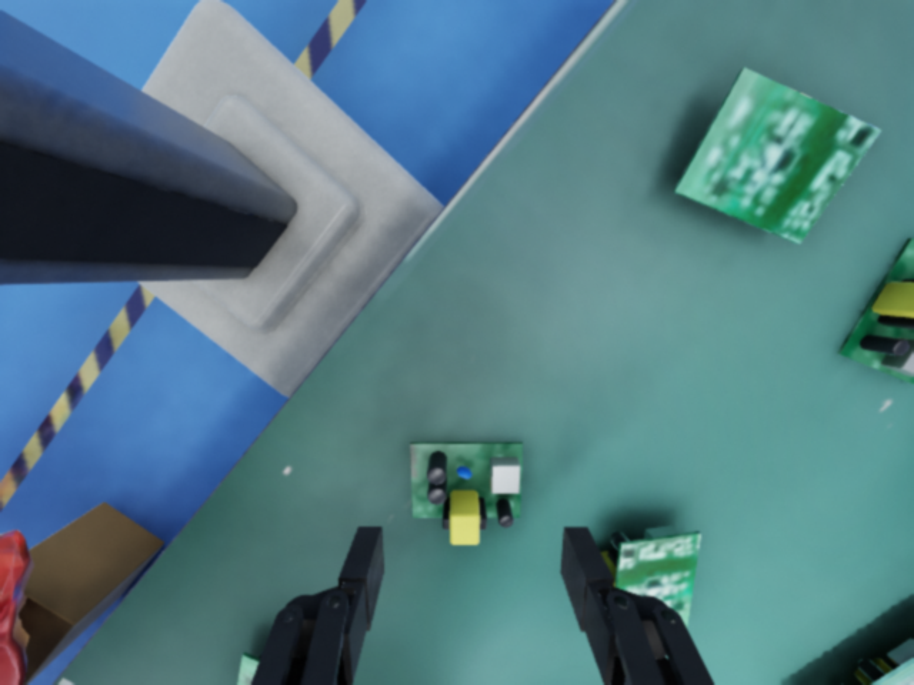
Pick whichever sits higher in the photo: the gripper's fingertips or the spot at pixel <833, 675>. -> The gripper's fingertips.
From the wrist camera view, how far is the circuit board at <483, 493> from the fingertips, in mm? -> 37 millimetres.
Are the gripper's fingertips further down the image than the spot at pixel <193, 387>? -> Yes.
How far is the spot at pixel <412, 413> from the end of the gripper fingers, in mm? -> 56 millimetres.
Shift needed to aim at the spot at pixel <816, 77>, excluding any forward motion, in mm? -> Right 120 millimetres, up 158 millimetres.
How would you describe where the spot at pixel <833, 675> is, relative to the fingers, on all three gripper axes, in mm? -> Right 183 millimetres, down 107 millimetres, forward 37 millimetres.
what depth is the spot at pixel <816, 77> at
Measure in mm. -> 118 millimetres.
